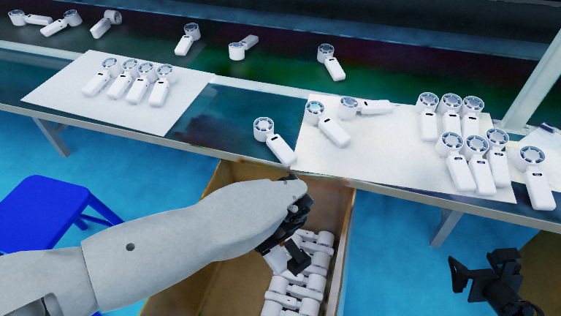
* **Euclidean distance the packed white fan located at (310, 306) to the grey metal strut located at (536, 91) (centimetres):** 84.8
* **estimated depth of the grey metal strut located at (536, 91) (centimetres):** 86.6
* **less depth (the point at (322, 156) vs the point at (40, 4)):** point at (322, 156)
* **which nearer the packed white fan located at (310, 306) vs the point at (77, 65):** packed white fan located at (310, 306)
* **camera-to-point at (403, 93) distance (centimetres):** 109.5
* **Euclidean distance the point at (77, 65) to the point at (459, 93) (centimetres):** 135.7
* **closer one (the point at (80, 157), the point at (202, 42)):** point at (202, 42)
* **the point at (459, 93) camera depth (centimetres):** 109.2
